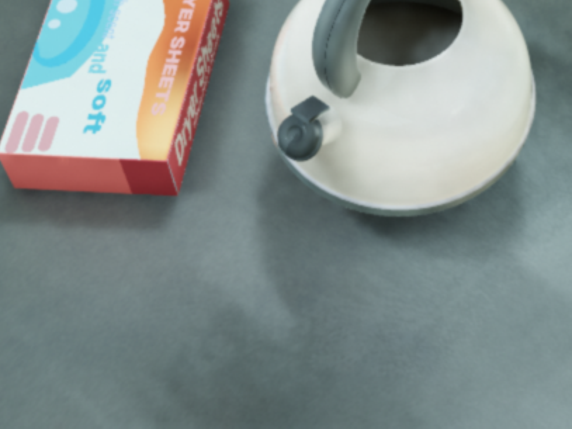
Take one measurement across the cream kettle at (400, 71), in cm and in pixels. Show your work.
Real size ≈ 12.0 cm
Edge pixels: (268, 123), (518, 25)
Size in the image = √((518 - 268)² + (123 - 25)²) = 269 px
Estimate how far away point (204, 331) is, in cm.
59.9
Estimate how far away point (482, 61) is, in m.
0.56
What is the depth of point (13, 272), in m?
0.61
